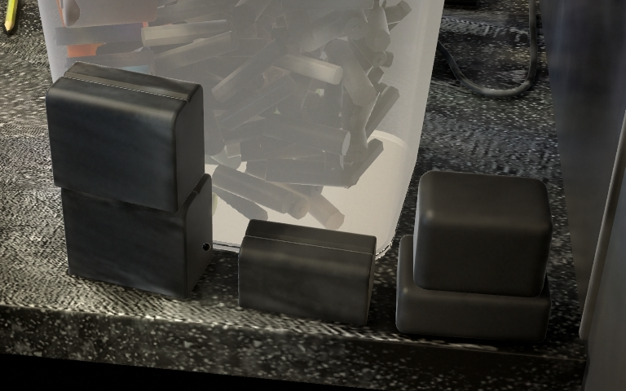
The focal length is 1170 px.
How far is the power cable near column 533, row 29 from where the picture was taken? 925mm
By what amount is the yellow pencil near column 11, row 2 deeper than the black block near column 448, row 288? 323mm
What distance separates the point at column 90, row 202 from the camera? 625mm
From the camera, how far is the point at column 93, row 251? 644mm
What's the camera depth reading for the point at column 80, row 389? 683mm
